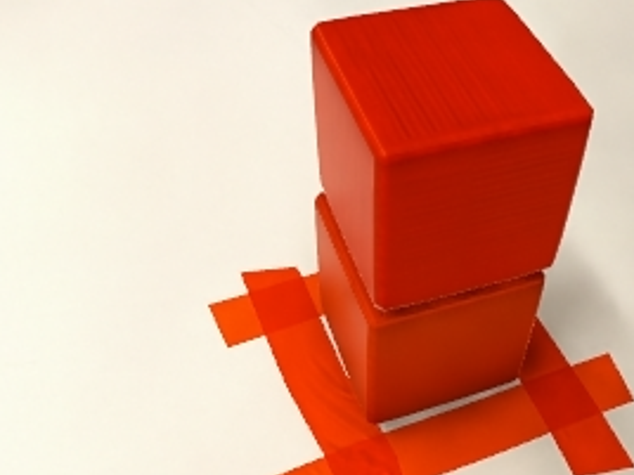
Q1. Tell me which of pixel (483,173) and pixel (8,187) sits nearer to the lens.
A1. pixel (483,173)

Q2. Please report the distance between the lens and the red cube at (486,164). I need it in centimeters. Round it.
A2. 16

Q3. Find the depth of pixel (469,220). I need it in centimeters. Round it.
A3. 17

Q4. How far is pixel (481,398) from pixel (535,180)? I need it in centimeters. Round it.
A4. 9

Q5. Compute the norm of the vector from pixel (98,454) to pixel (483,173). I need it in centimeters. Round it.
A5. 13

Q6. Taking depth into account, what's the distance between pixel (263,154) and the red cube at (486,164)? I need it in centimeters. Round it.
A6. 16

